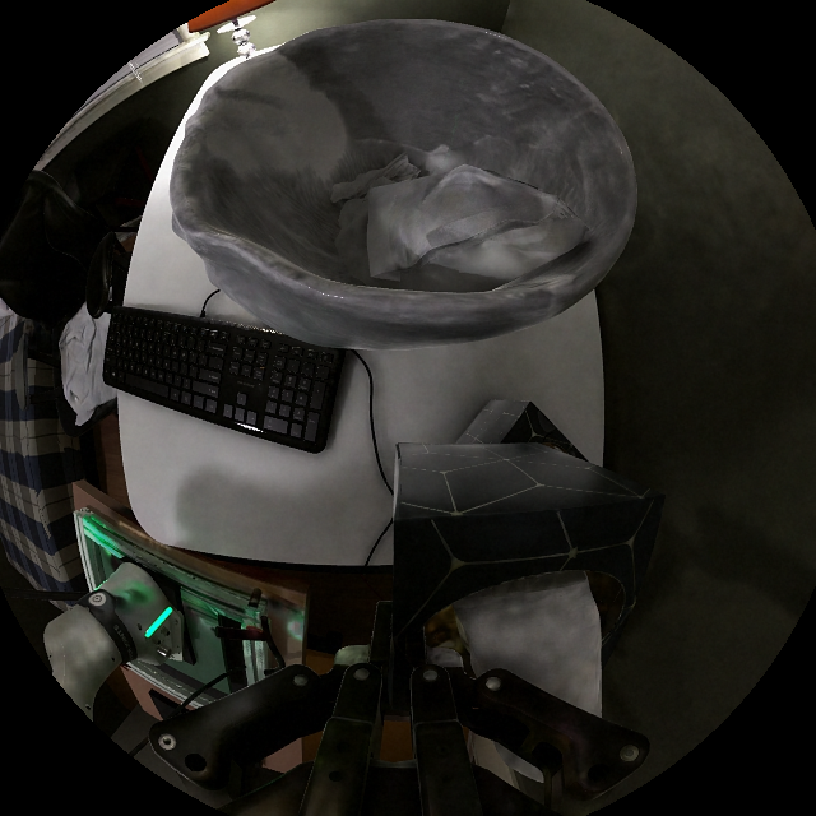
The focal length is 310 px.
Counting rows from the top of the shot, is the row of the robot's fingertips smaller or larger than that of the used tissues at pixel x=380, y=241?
larger

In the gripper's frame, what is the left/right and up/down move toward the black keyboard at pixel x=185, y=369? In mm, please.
left 307 millimeters / up 132 millimeters

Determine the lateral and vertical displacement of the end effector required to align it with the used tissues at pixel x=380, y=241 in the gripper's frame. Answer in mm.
left 15 millimeters / up 200 millimeters

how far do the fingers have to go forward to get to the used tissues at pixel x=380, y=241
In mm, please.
85 millimeters

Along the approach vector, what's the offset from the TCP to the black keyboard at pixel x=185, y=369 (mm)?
242 millimeters

